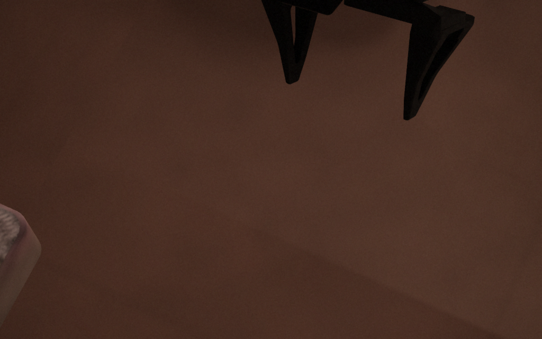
The photo places the surface at (x=453, y=46) at a depth of 926 mm.
The depth of the surface at (x=299, y=41) exceeds that of the surface at (x=328, y=1) by 146 mm.
The straight-line distance between the surface at (x=299, y=41) and the surface at (x=432, y=64) is 100 mm.
The 3D distance between the surface at (x=453, y=46) and the surface at (x=445, y=60) comes to 11 mm.
The range from the camera to the surface at (x=442, y=62) is 930 mm.
The real-world distance between the surface at (x=290, y=50) and the surface at (x=328, y=1) is approximately 132 mm.
